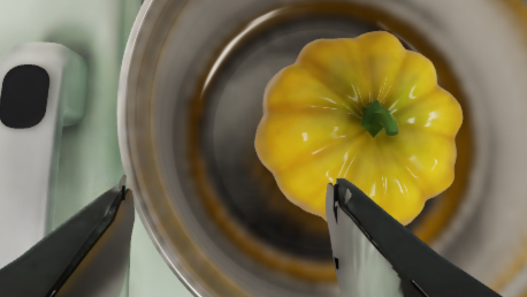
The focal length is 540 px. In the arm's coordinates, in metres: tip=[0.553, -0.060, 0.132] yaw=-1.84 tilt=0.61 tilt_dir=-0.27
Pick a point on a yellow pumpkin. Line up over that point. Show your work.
Yellow pumpkin: pixel (375, 135)
Where the gripper would land: (234, 203)
Offset right in the picture ≈ 0.052 m
Offset up in the picture ≈ 0.025 m
Picture right, in the arm's axes = (cos(yaw), sin(yaw)) = (cos(-1.84), sin(-1.84)) = (-0.266, -0.964)
Picture up, in the arm's axes = (-sin(yaw), cos(yaw)) = (0.964, -0.266)
Move = offset right * picture right + offset up * picture up = 0.052 * (-0.266, -0.964) + 0.025 * (0.964, -0.266) = (0.010, -0.057) m
Target = tip + move = (0.553, -0.060) + (0.010, -0.057) = (0.563, -0.117) m
Length of the move = sqrt(0.010^2 + (-0.057)^2) = 0.058 m
Lined up already (within 0.02 m)? 0.058 >= 0.02, so no
